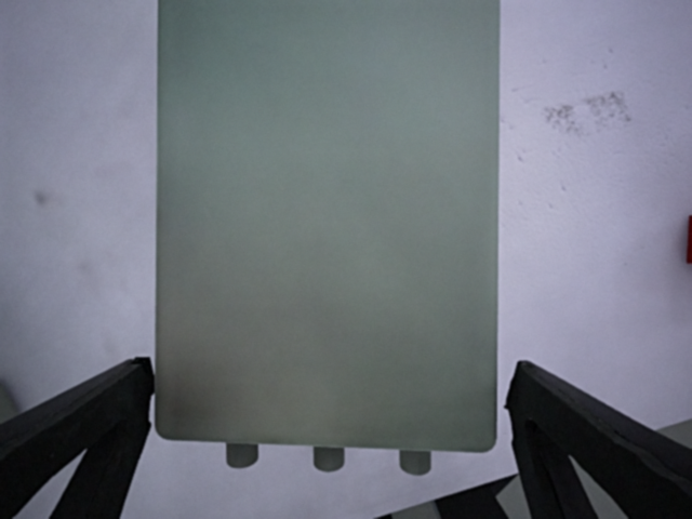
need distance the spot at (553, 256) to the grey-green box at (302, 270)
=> ~0.213 m.
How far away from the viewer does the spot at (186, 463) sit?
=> ~0.244 m.
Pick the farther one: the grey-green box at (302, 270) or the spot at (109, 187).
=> The spot at (109, 187).
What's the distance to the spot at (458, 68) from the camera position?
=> ~0.087 m.
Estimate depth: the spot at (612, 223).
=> ~0.245 m.
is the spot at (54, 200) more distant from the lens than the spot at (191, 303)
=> Yep.
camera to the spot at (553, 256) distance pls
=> ~0.245 m.
